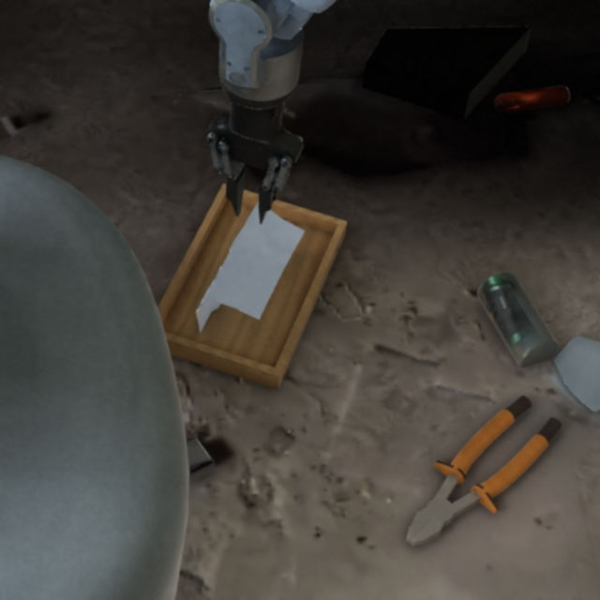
| depth at the translucent cylinder at pixel [518, 313] | 147 centimetres |
| the white sheet at pixel [273, 247] distance to camera | 147 centimetres |
| distance camera to the wooden tray at pixel [189, 349] | 143 centimetres |
| the dark crate at pixel [425, 81] camera distance | 168 centimetres |
| straight-line distance the wooden tray at pixel [189, 349] to point [4, 157] | 29 centimetres |
| the orange handled pliers at pixel [427, 527] depth | 132 centimetres |
| Euclidean point [108, 449]–the dark crate at pixel [425, 81] | 79 centimetres |
| the white sheet at pixel [273, 247] to the orange handled pliers at pixel [427, 527] straight line | 35 centimetres |
